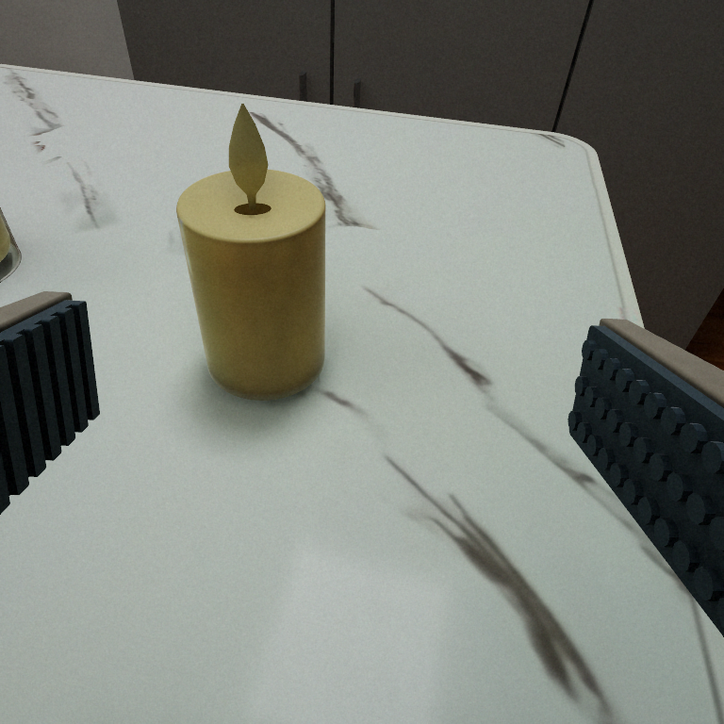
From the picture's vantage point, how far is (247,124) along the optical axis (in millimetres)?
168

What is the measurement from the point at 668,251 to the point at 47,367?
3.905 ft

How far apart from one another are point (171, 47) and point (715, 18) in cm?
89.4

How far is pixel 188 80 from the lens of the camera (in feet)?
3.47

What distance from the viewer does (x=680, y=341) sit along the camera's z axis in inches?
46.97

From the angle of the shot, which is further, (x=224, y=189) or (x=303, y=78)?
(x=303, y=78)

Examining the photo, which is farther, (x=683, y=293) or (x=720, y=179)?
(x=683, y=293)

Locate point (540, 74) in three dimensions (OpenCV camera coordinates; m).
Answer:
(0.292, -0.470, 0.913)

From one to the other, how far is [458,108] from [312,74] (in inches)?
10.54

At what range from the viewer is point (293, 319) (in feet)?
0.64

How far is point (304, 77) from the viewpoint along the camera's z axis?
0.99 meters

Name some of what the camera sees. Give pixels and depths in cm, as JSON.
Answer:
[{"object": "yellow led candle", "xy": [224, 218], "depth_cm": 18.2}]

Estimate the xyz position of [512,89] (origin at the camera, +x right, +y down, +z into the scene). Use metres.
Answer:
(0.252, -0.458, 0.937)

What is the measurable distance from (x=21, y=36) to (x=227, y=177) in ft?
6.01

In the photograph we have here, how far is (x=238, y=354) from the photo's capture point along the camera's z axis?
20.2 cm

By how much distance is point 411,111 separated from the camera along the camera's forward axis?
1.00 m

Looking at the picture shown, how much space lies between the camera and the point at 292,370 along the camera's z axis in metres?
0.21

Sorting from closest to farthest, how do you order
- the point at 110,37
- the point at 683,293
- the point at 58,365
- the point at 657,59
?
the point at 58,365 → the point at 657,59 → the point at 683,293 → the point at 110,37
